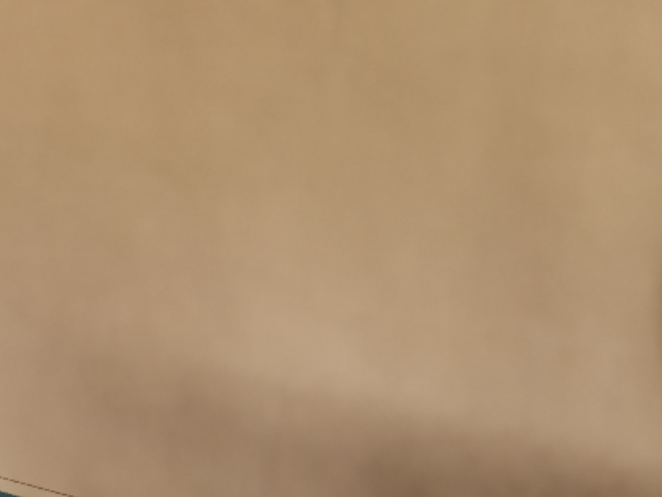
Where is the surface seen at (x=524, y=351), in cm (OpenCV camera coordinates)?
(1.9, 1.0, 6.9)

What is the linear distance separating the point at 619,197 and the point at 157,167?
5.0cm

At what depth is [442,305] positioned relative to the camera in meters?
0.072

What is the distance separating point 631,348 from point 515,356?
0.011 meters

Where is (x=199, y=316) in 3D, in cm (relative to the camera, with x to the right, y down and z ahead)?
(-1.5, 0.8, 8.1)

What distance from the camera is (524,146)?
69mm

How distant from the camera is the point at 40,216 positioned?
89 millimetres

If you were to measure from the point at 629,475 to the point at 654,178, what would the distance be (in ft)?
0.091

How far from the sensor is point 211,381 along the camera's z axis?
8.1 centimetres

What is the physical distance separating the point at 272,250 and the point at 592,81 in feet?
0.120

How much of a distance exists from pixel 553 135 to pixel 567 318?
0.058 ft

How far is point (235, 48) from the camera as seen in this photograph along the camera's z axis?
8.0cm

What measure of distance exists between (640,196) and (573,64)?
1.4 cm

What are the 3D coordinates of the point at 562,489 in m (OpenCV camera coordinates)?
(0.022, 0.023, 0.068)

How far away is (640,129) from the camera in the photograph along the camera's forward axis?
0.066m

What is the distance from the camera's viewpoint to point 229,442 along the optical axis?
0.080 meters

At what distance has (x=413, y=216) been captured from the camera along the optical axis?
73mm

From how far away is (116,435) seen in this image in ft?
0.279
